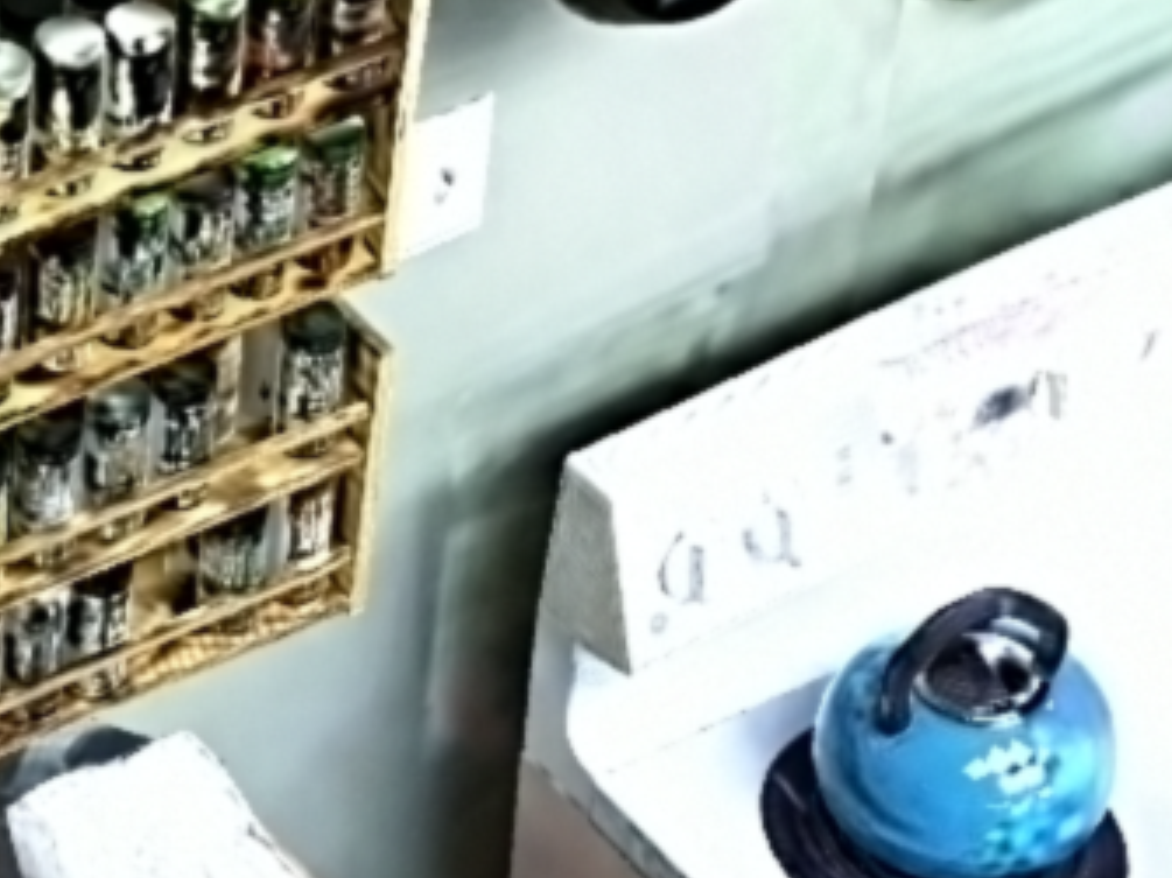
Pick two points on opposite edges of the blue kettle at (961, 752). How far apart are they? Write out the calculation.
Physical span ≈ 20.0 cm
Edges: (831, 811), (1104, 689)
Span in pixels = √((1104 - 831)² + (811 - 689)²) = 299 px
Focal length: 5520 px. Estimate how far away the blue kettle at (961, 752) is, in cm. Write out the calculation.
Depth = focal length · physical span / span in pixels = 5520 · 20.0 / 299 = 369.2 cm
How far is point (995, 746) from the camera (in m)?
3.599
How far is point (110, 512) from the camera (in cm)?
332.4
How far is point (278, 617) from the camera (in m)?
3.500
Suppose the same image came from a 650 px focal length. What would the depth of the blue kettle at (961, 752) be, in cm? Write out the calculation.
Depth = focal length · physical span / span in pixels = 650 · 20.0 / 299 = 43.5 cm
